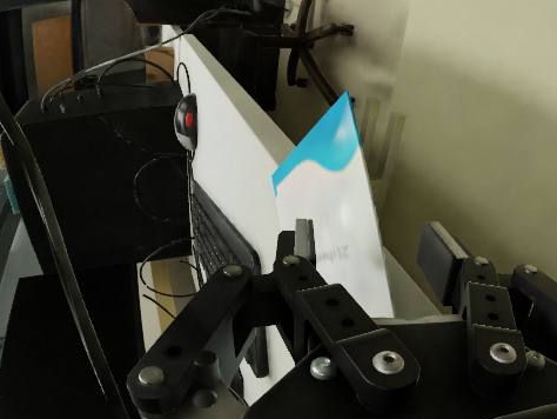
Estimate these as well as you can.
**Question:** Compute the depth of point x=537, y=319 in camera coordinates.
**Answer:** 0.098 m

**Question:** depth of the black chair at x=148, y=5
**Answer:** 1.122 m

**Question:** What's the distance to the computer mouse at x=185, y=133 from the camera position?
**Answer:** 0.688 m

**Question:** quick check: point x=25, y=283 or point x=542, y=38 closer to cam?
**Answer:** Point x=542, y=38

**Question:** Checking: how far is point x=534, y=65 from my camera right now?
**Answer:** 0.694 m

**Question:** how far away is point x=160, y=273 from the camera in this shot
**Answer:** 1.204 m

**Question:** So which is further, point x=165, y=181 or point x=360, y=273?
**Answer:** Point x=165, y=181

